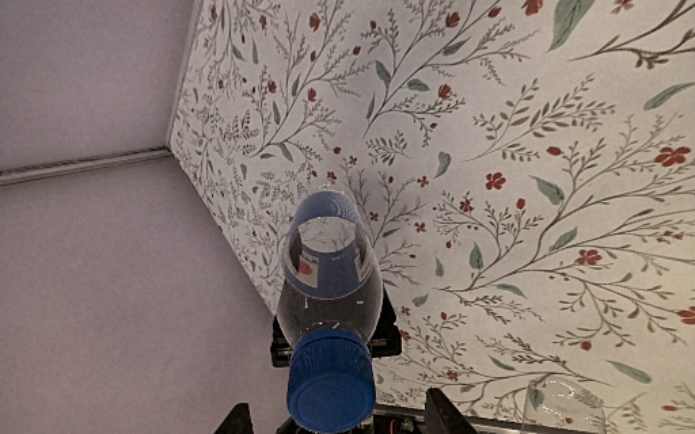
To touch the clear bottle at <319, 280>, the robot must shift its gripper 7 mm to the left, 21 mm up and 43 mm forward.
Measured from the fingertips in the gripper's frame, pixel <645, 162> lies 215 mm to the right, 61 mm up and 117 mm forward.
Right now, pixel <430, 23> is 282 mm from the gripper tips.
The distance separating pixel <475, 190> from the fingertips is 233 mm.
